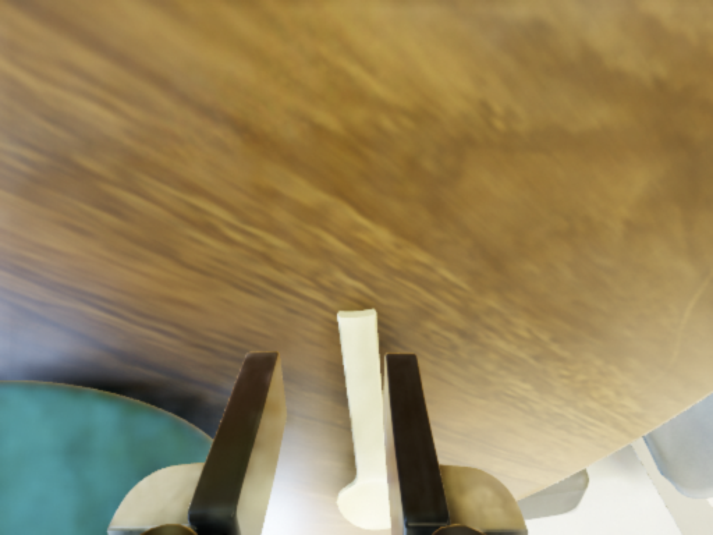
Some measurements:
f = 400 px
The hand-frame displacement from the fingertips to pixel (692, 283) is 9.6 centimetres to the right, 1.4 centimetres up and 2.2 centimetres forward.
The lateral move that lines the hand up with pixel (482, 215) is 3.4 centimetres to the right.
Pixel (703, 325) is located 11.3 centimetres from the end effector's fingertips.
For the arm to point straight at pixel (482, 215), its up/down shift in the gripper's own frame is 3.6 centimetres up.
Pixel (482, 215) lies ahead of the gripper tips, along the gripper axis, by 1.6 centimetres.
